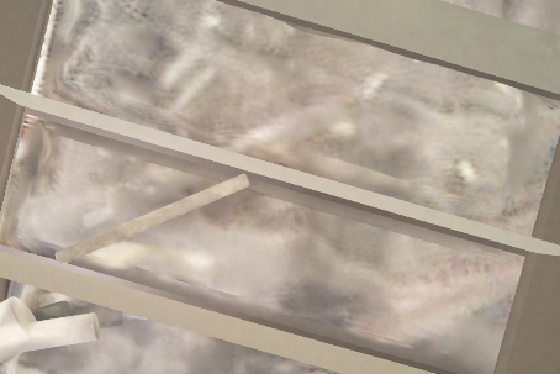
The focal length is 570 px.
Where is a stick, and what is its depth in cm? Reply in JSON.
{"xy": [227, 188], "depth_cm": 16.2}
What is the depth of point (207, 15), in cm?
16.2
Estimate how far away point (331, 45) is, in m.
0.165
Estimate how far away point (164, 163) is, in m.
0.169
